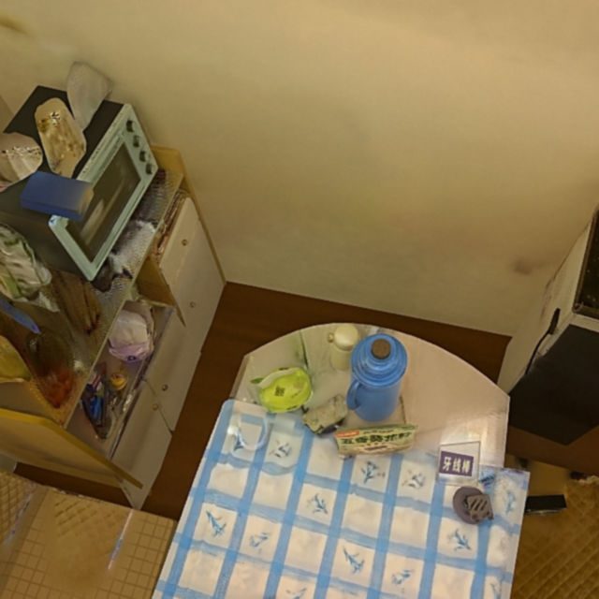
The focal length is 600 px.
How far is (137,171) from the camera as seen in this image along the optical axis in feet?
5.96

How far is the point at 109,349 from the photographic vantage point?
6.586ft

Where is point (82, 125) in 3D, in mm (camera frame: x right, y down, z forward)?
(-588, -471, 1617)

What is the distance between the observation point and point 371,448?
1.46 m

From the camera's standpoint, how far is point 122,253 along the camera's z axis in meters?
1.82

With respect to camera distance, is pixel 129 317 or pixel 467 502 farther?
pixel 129 317

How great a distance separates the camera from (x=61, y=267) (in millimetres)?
1743

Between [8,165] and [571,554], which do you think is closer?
[8,165]

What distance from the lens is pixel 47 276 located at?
5.541 ft

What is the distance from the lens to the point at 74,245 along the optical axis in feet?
5.31

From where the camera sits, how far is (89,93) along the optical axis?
164.4 centimetres

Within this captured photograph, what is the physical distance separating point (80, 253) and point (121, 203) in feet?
0.71

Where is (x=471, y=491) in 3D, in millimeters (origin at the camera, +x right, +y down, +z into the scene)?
(431, 482, 1494)

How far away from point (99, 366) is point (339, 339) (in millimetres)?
889

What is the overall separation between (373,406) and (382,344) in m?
0.23

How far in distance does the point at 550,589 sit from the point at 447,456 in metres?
0.56

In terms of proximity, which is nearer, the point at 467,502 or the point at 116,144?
the point at 467,502
